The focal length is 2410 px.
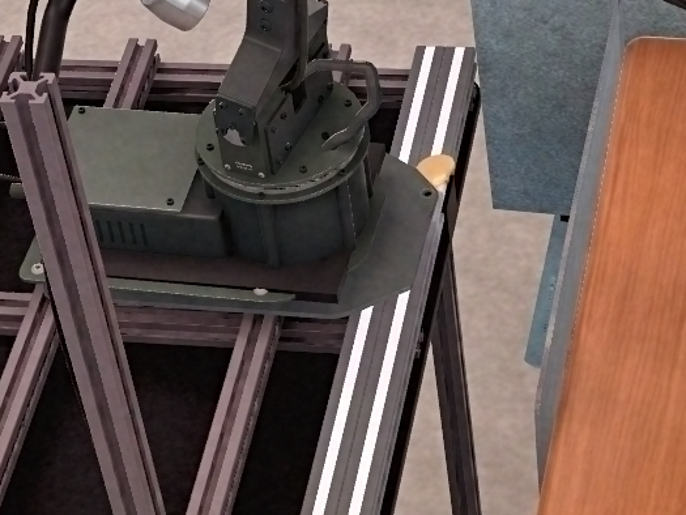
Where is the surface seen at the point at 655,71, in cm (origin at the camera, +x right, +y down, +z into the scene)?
(20.0, -12.0, 155.4)

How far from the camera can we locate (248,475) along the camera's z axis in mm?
1397

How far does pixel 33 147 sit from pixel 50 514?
1.350ft

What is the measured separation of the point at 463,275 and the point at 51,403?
1.00 m

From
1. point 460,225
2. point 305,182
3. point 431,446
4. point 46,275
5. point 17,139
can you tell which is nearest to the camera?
point 17,139

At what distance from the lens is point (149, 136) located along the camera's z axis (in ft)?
4.82

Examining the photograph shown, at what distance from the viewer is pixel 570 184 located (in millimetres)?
1720

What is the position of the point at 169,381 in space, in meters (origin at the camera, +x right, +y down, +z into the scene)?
(-0.106, 0.075, 1.459)

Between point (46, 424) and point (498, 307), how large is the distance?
38.92 inches

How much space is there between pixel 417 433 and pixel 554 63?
0.70m

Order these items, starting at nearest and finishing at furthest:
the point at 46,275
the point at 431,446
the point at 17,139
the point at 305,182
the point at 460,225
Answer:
the point at 17,139
the point at 46,275
the point at 305,182
the point at 431,446
the point at 460,225

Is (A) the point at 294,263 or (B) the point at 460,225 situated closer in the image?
(A) the point at 294,263

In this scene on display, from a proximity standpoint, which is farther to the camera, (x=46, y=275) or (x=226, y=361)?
(x=226, y=361)

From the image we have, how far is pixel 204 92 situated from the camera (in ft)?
5.39

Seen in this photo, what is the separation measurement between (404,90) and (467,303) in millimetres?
798

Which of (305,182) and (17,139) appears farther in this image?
(305,182)

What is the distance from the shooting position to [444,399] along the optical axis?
181.3 centimetres

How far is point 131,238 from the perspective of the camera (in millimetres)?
1442

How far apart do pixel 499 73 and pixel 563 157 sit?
0.282 ft

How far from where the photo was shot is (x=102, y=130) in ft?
4.85

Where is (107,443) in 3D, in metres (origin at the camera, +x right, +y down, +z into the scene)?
(-0.114, 0.090, 1.159)

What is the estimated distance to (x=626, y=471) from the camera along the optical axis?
1315 millimetres

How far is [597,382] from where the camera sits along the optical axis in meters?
1.36
